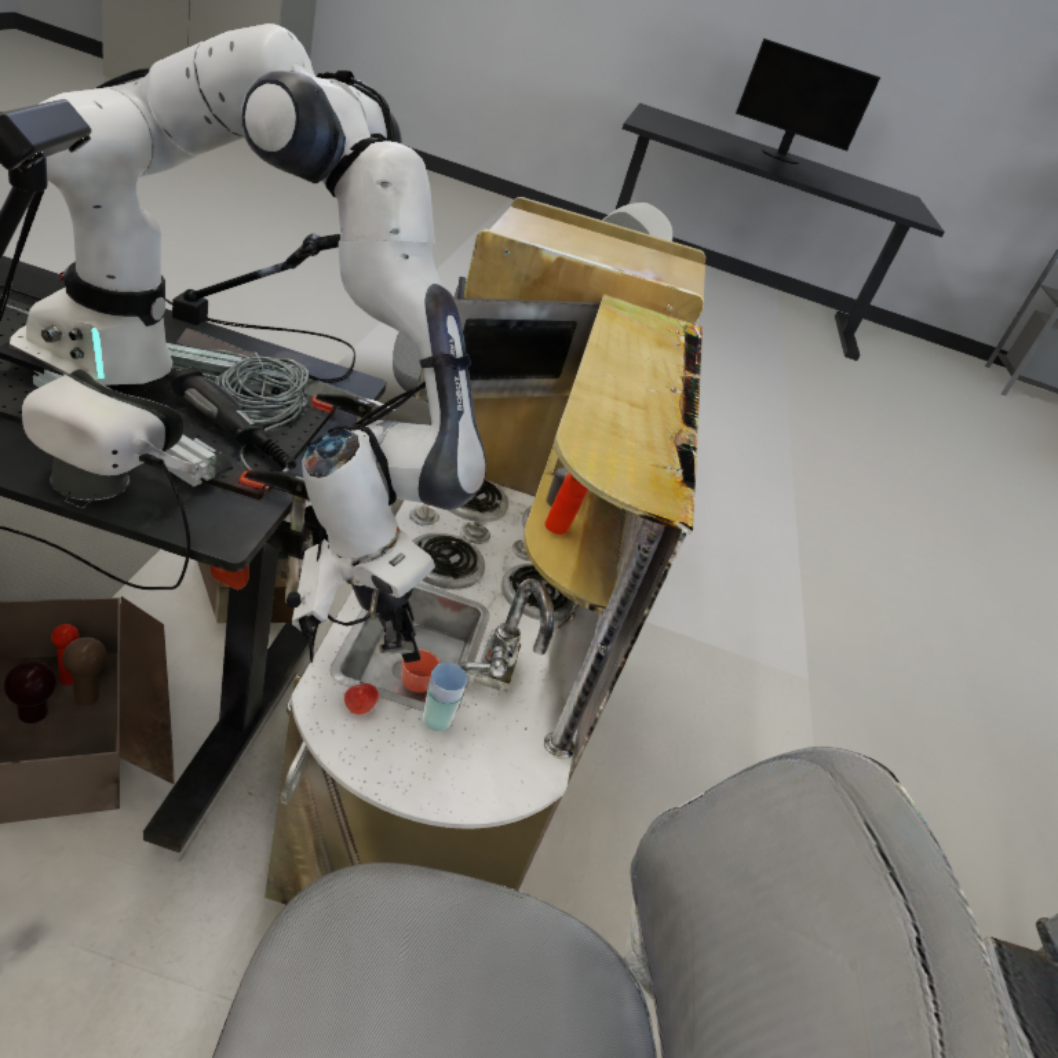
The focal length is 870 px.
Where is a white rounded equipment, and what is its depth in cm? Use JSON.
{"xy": [146, 427], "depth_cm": 109.2}
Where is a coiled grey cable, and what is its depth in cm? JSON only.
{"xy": [258, 402], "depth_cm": 136.2}
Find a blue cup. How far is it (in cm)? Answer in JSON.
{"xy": [451, 686], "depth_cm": 116.7}
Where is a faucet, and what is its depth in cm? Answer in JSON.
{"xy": [510, 626], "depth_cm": 123.6}
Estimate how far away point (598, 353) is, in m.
1.249
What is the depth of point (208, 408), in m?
1.305
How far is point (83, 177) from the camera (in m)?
1.065
